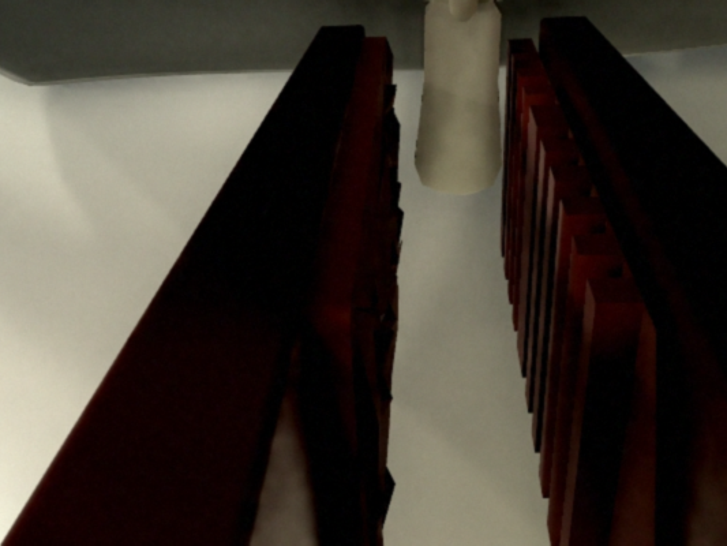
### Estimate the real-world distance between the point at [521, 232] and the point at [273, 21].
~1.4 in

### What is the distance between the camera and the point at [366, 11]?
~2.9 in

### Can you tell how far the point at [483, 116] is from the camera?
~2.5 in

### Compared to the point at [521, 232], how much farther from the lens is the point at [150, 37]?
~1.0 in

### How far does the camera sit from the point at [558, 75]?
~2.4 in

